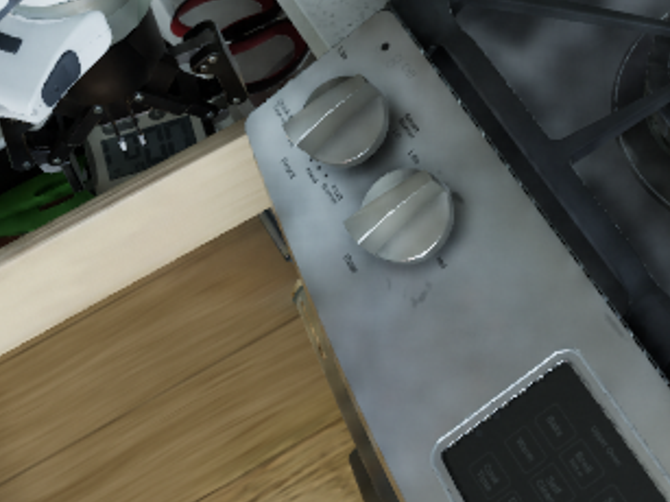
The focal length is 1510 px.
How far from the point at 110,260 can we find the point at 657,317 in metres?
0.39

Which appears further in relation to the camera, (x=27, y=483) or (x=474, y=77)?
(x=27, y=483)

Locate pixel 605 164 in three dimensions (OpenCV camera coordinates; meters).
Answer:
(0.157, -0.050, 0.872)

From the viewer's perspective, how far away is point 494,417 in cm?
77.2

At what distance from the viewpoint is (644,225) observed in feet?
2.80

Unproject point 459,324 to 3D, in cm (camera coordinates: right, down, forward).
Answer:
(6.5, 3.8, 79.0)

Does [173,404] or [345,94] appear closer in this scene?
[345,94]

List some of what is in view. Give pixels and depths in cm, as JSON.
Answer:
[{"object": "range knob", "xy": [409, 210], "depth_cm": 79.1}]

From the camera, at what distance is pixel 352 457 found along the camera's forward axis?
1.25 meters

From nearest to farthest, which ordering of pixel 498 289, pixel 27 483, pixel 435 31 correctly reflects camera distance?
pixel 498 289 < pixel 435 31 < pixel 27 483

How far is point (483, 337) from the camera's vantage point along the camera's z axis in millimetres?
783

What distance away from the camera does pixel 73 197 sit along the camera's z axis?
1032 mm

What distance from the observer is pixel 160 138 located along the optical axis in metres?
1.03

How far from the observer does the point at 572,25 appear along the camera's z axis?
914 mm

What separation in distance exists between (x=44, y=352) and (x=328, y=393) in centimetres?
34.6

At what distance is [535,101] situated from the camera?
0.89 m

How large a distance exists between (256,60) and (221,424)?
2.510 feet

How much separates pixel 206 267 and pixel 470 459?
1.10 metres
